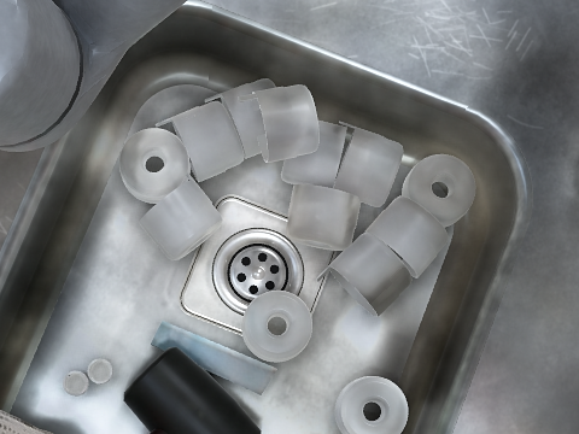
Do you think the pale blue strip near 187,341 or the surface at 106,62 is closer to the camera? the surface at 106,62
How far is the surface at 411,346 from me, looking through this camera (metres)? roughly 1.27 m
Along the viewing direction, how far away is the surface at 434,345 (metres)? roughly 1.27 m
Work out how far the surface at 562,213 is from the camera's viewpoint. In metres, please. roughly 1.18 m
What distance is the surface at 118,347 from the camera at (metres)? roughly 1.26 m
